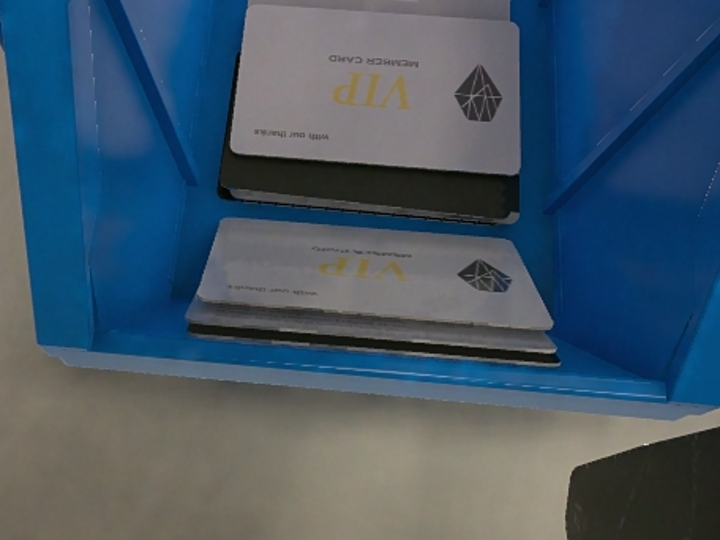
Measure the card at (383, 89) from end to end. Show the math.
True size ≈ 8.5 cm
Opposite edges: (238, 79), (519, 99)
Size in the image = √((519 − 238)² + (99 − 79)²) = 282 px
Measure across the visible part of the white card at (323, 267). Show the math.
True size ≈ 8.5 cm
Opposite edges: (208, 258), (533, 285)
Size in the image = √((533 − 208)² + (285 − 258)²) = 326 px
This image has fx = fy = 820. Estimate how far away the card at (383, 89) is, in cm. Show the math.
Depth = focal length × true size / size in the image = 820 × 8.5 / 282 = 24.7 cm
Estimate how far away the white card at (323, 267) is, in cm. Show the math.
Depth = focal length × true size / size in the image = 820 × 8.5 / 326 = 21.4 cm
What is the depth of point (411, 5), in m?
0.268
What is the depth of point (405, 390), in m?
0.186
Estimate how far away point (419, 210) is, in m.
0.238
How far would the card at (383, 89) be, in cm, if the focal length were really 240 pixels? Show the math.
Depth = focal length × true size / size in the image = 240 × 8.5 / 282 = 7.2 cm
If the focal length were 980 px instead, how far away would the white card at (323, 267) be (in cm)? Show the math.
Depth = focal length × true size / size in the image = 980 × 8.5 / 326 = 25.6 cm
